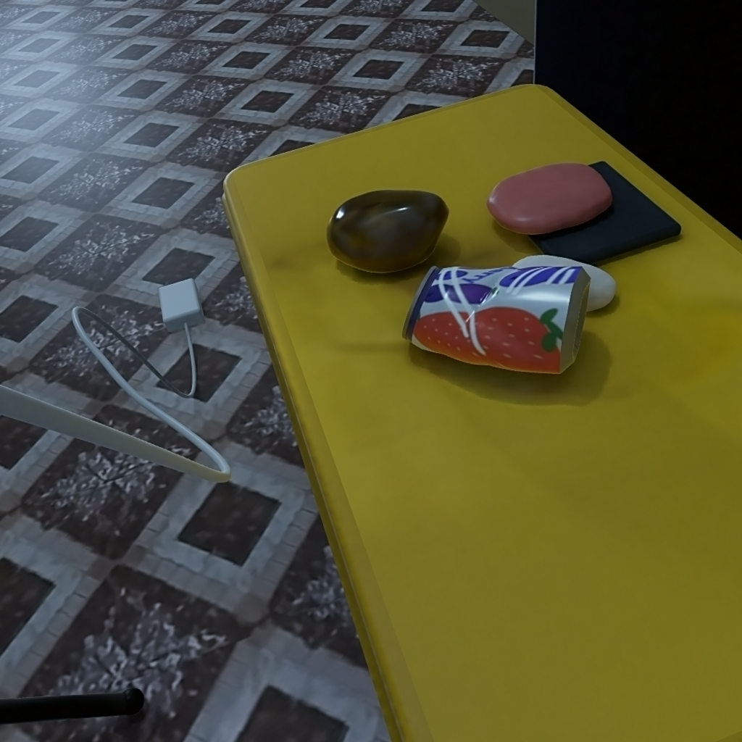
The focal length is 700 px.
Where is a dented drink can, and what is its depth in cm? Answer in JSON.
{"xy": [486, 322], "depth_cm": 43.8}
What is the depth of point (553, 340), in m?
0.42
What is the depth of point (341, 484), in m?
0.43
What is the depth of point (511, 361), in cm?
43.7
